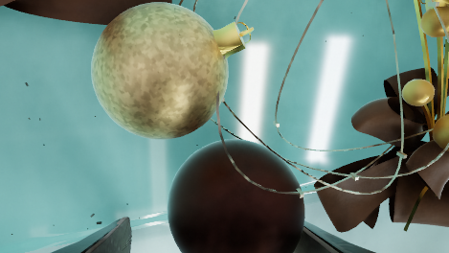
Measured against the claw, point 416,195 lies right.
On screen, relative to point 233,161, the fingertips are lower.
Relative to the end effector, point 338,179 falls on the right.
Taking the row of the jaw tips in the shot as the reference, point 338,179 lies above it.
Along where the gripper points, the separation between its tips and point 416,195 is 1.0 cm.
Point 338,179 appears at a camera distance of 14.8 cm.
